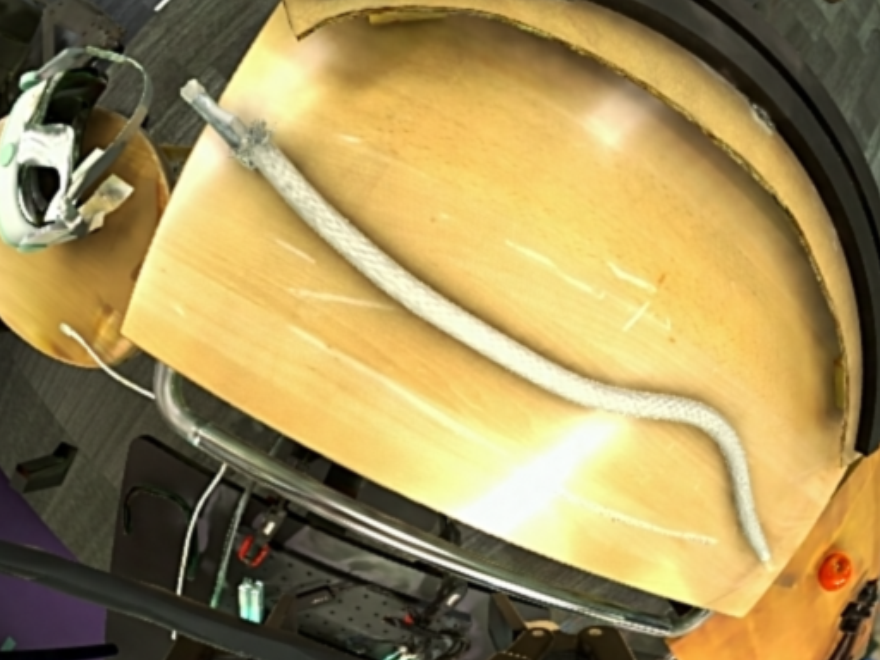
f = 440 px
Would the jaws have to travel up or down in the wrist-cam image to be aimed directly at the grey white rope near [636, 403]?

Up.

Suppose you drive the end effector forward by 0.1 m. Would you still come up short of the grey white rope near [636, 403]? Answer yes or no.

No.

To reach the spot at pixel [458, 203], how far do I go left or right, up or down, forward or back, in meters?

0.042 m right; 0.216 m up; 0.060 m forward.

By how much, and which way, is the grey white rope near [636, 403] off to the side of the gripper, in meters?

0.168 m right.

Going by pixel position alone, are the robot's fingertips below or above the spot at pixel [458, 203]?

Below.

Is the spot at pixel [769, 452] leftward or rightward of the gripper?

Right.

